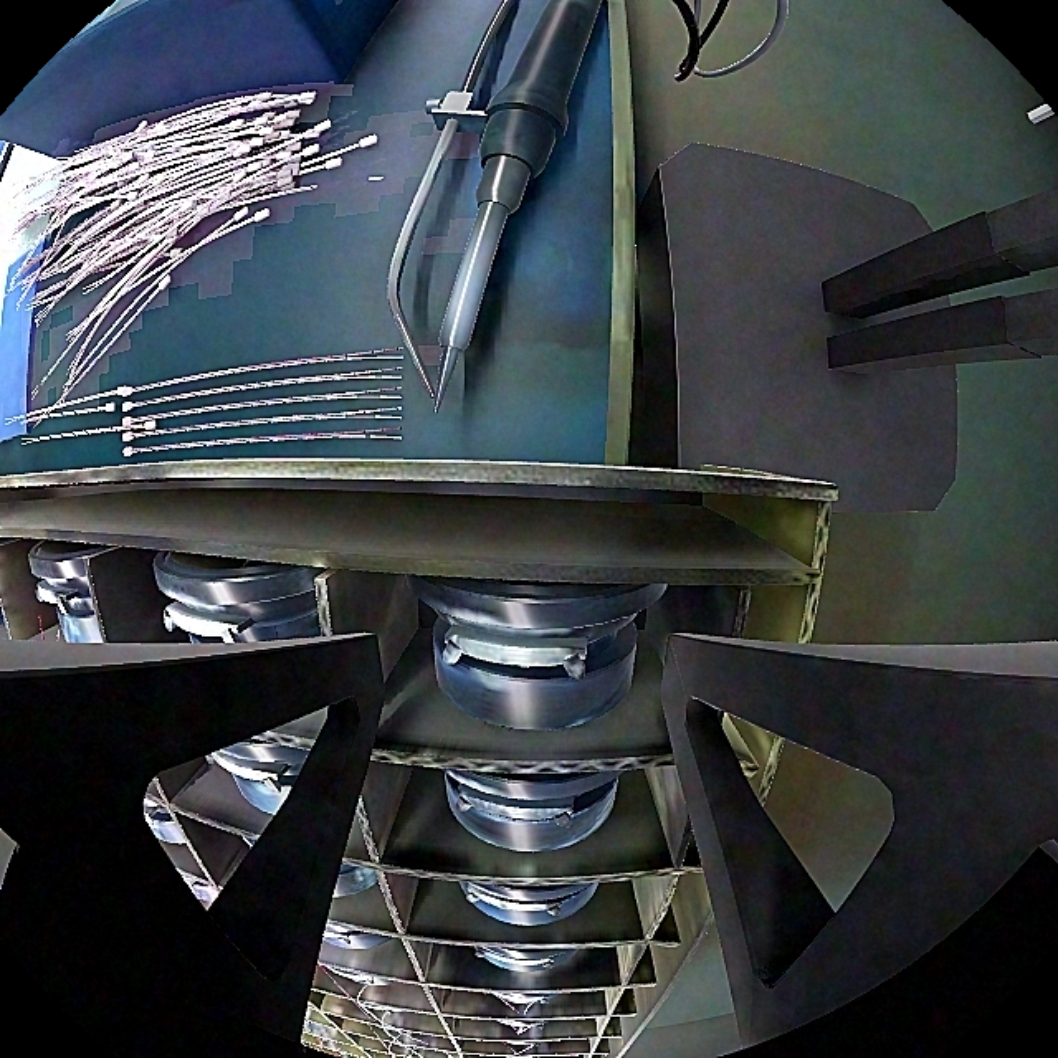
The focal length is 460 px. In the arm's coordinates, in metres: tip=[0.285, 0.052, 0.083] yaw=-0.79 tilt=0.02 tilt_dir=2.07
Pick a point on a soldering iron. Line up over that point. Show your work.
Soldering iron: at (511, 114)
Where the gripper would land: (523, 655)
Error right in the image ≈ -0.003 m
Error up in the image ≈ 0.136 m
Image right, in the arm's axes = (cos(yaw), sin(yaw)) = (cos(-0.79), sin(-0.79)) = (0.704, -0.710)
Image up, in the arm's axes = (-sin(yaw), cos(yaw)) = (0.710, 0.704)
Move = error right · image right + error up · image up = -0.003 · (0.704, -0.710) + 0.136 · (0.710, 0.704) = (0.094, 0.098) m
New position = tip + move = (0.285, 0.052) + (0.094, 0.098) = (0.379, 0.150) m
Length of the move = √(0.094² + 0.098²) = 0.136 m
Lined up already (within 0.02 m)? 0.136 ≥ 0.02, so no
